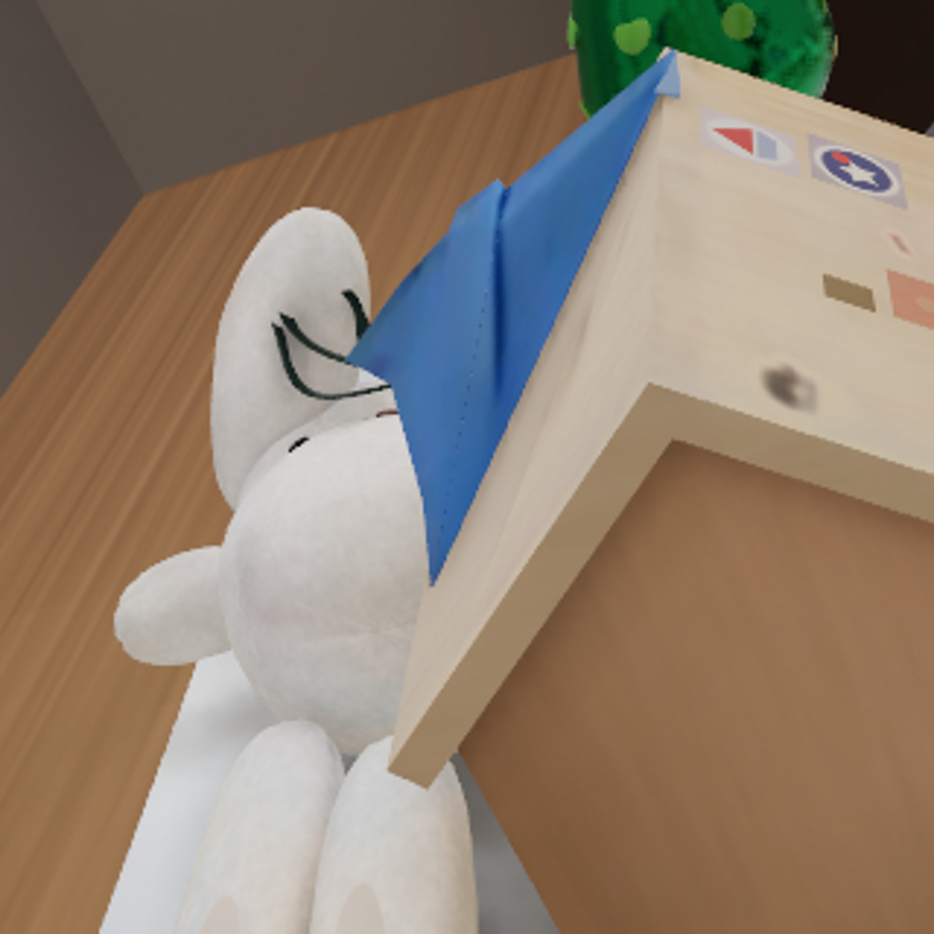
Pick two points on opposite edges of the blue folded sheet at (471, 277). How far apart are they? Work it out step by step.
Physical size ≈ 4.9 cm
Edge pixels: (426, 255), (554, 319)
Apparent size = √((554 − 426)² + (319 − 255)²) = 143 px
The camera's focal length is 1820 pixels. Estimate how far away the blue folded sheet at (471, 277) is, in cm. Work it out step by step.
Distance from the camera = focal length × physical size / apparent size = 1820 × 4.9 / 143 = 62.4 cm
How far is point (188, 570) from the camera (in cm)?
84.1
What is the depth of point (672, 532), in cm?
50.4
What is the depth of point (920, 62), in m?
2.40
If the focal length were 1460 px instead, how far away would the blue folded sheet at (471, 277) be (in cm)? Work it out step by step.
Distance from the camera = focal length × physical size / apparent size = 1460 × 4.9 / 143 = 50.0 cm
